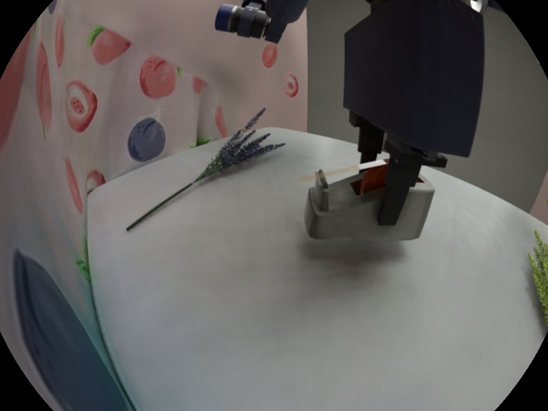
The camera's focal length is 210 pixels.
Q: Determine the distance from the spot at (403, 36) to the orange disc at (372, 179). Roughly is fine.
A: Approximately 12 centimeters.
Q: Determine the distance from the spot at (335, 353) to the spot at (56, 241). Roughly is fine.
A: Approximately 23 centimeters.
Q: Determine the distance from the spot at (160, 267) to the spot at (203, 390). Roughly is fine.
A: Approximately 13 centimeters.
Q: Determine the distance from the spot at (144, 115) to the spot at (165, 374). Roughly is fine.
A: Approximately 51 centimeters.
